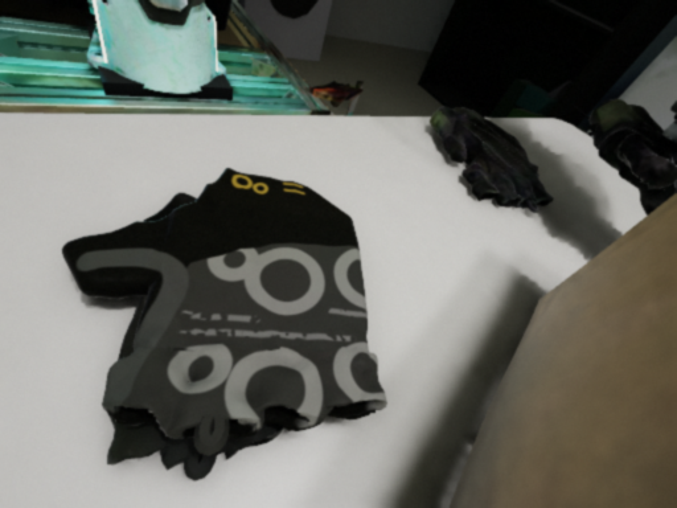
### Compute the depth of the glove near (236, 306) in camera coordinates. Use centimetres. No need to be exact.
Roughly 15 centimeters

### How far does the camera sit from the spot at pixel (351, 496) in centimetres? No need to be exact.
Roughly 14 centimeters

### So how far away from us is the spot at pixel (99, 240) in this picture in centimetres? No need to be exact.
Roughly 16 centimeters

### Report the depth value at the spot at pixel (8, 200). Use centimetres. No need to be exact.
Roughly 19 centimeters

